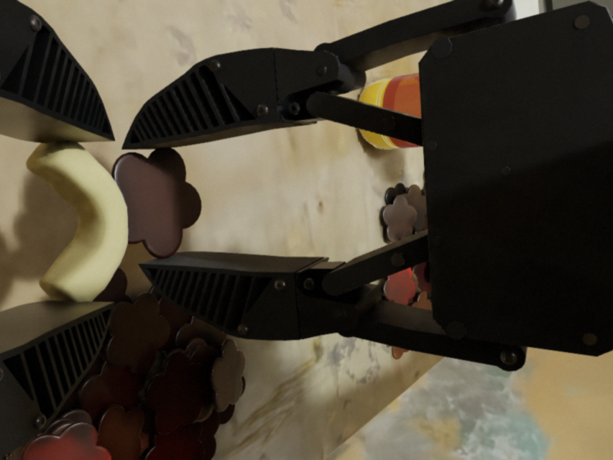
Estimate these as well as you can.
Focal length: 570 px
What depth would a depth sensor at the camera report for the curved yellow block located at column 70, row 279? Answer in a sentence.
The curved yellow block located at column 70, row 279 appears at a camera distance of 17.3 cm.
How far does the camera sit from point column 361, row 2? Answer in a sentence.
Point column 361, row 2 is at a depth of 44.8 cm.
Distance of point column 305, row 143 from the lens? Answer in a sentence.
Looking through the camera, point column 305, row 143 is about 40.1 cm away.
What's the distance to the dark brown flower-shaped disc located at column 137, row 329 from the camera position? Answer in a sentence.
Seen from the camera, the dark brown flower-shaped disc located at column 137, row 329 lies at a depth of 28.9 cm.
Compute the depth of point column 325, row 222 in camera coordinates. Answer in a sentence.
The camera's distance to point column 325, row 222 comes out to 42.1 cm.
